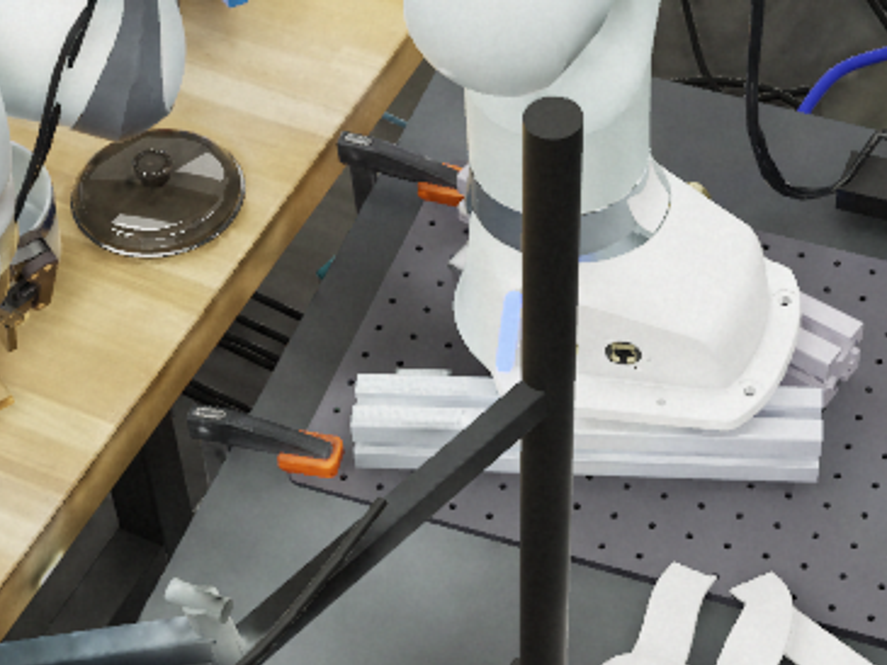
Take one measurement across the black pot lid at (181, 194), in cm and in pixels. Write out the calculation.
True size ~ 12.3 cm
Opposite edges: (70, 194), (244, 194)
Size in the image = 244 - 70 = 174 px
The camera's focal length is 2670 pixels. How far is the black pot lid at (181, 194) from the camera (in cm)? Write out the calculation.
Distance from the camera = focal length * true size / size in the image = 2670 * 12.3 / 174 = 188.7 cm
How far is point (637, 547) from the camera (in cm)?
170.1
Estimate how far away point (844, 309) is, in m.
1.812
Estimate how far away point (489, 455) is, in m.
1.337
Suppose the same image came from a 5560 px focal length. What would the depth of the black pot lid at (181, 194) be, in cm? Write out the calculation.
Distance from the camera = focal length * true size / size in the image = 5560 * 12.3 / 174 = 393.0 cm
